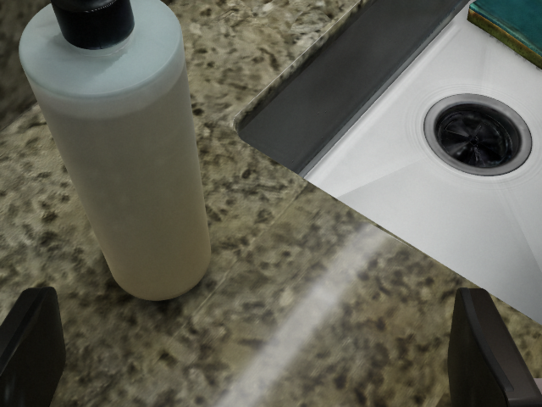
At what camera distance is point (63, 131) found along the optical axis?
241 millimetres

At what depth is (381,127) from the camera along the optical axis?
64.9cm

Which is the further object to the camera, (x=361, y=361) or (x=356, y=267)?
(x=356, y=267)

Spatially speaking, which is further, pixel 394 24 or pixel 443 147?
pixel 443 147

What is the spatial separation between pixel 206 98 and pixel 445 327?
0.23 meters

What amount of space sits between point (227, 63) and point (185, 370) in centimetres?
24.1

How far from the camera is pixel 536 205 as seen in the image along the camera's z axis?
0.60m

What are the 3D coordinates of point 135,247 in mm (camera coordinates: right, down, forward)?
(-68, 22, 307)

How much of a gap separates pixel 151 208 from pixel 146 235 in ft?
0.07

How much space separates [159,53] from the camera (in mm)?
230

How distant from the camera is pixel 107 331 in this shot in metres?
0.35

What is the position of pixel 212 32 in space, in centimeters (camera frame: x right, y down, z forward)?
(-4.6, -13.6, 49.3)

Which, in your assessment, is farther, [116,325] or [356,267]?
[356,267]

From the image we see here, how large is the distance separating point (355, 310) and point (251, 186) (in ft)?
0.35

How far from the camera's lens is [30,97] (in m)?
0.44

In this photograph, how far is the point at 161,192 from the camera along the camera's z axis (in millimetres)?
276

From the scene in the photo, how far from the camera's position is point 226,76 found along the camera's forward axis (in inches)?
18.34
